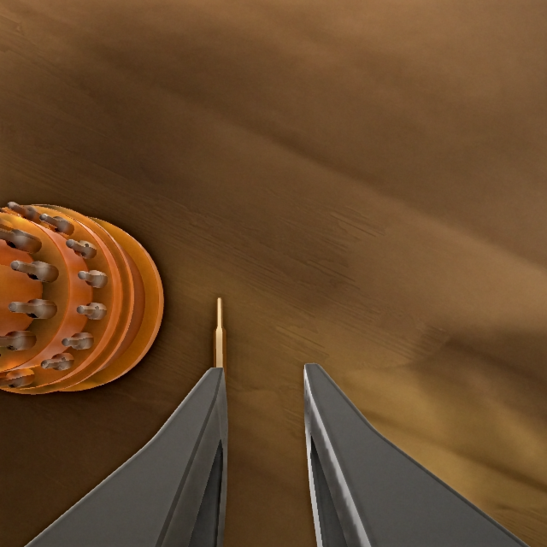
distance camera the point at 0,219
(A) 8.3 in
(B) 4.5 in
B
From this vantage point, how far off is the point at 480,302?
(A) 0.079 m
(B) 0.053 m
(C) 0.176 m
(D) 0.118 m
C
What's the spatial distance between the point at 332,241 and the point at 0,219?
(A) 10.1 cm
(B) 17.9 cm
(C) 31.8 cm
A
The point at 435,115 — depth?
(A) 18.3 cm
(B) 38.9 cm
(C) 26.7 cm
A
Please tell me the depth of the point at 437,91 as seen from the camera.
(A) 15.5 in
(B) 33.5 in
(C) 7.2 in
C
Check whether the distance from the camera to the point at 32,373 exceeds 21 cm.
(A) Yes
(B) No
B
